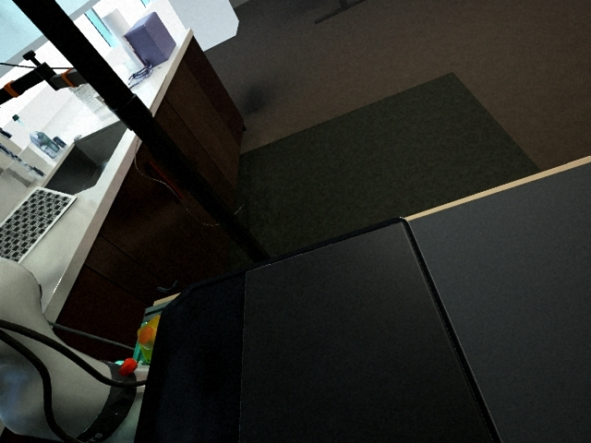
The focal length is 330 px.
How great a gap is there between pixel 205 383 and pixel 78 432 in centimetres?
21.0

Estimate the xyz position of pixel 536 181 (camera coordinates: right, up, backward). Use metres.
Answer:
(0.465, 0.077, -0.630)

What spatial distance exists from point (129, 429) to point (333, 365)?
35.9 cm

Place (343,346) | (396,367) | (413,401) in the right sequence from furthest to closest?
(343,346), (396,367), (413,401)

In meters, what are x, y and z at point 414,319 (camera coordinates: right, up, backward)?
(0.127, -0.105, -0.350)

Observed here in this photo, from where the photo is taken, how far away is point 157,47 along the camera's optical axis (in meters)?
1.897

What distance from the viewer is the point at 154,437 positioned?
0.411 m

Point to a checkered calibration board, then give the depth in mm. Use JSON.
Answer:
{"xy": [42, 218], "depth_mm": 1146}

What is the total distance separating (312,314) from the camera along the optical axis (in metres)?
0.403

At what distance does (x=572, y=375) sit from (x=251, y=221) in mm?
1795

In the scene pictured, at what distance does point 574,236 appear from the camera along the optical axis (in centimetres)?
54.1

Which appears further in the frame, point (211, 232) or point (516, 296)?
point (211, 232)

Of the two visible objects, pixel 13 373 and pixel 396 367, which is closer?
pixel 396 367

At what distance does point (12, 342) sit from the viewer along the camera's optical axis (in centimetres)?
36.7

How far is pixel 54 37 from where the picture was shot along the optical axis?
38.4 centimetres

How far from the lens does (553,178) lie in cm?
62.0

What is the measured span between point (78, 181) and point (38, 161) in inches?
7.48

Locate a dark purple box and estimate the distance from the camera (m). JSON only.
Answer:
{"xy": [158, 39], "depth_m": 1.905}

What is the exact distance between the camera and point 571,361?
0.445m
